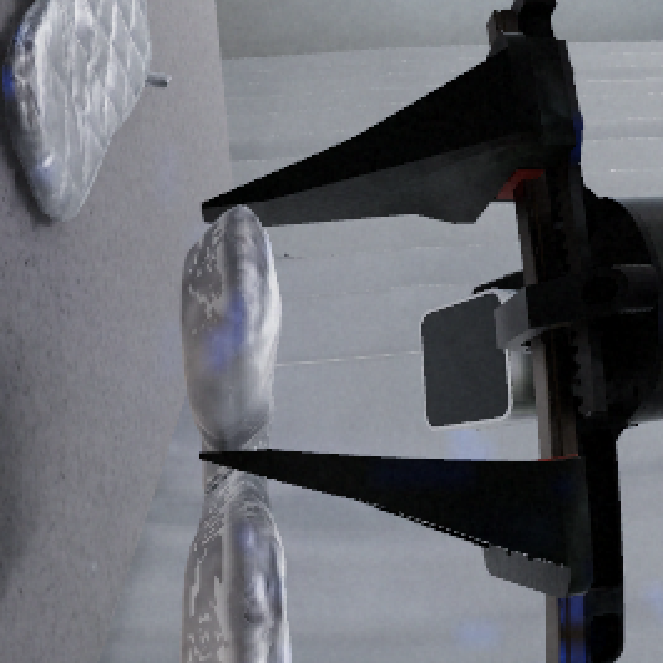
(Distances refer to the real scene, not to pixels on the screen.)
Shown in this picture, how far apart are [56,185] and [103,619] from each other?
1.078ft

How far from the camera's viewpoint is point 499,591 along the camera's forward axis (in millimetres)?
596

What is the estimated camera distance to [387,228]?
1.23m

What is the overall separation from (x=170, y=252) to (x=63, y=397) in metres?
0.30

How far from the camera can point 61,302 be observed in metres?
0.47

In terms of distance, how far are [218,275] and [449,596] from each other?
1.670ft

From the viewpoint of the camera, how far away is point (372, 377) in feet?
2.88

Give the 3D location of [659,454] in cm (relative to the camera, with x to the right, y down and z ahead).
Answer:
(31.2, 12.9, 71.2)

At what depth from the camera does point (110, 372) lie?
1.870 feet

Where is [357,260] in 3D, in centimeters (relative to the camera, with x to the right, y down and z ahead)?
(3.7, -10.0, 111.7)

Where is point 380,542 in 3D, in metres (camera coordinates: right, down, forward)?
(0.043, 0.177, 0.648)

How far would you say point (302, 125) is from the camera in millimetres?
1716

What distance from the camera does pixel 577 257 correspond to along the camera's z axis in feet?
0.58

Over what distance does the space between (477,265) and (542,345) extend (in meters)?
0.94

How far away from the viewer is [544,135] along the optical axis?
172mm

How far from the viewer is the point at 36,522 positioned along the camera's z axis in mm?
432
